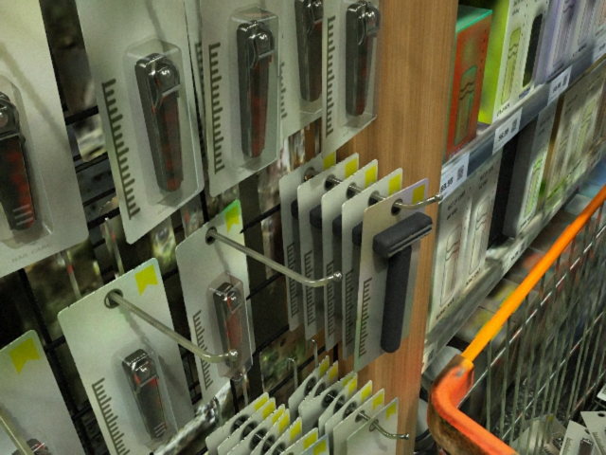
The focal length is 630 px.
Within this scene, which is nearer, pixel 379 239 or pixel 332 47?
pixel 332 47

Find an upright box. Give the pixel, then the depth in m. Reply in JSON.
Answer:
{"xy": [561, 43], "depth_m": 0.965}

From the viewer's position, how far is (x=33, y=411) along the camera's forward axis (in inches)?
10.96

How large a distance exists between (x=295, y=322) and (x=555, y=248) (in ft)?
1.17

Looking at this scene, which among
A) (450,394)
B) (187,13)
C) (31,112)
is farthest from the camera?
(450,394)

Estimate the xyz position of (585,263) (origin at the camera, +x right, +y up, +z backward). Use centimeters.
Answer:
(71.7, -9.2, -160.4)

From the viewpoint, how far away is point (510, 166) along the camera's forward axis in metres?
1.08

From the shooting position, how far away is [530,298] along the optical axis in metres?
1.23

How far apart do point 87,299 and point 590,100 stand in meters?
1.20

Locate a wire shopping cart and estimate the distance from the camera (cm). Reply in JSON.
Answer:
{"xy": [470, 436], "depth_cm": 51.4}

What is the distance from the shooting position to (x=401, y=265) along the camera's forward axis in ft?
1.17

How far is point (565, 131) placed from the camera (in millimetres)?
1174

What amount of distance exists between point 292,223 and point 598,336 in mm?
658

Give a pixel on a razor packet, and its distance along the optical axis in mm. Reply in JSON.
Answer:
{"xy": [396, 288], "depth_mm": 366}

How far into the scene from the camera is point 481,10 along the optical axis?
74.5 centimetres

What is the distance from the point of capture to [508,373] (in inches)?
50.24

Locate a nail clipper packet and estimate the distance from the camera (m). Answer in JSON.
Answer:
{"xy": [349, 111], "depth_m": 0.321}

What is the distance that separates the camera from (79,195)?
0.849 feet

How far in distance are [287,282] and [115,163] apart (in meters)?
0.18

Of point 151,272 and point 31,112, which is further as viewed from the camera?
point 151,272

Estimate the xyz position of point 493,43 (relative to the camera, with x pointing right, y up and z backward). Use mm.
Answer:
(249, 241, -827)
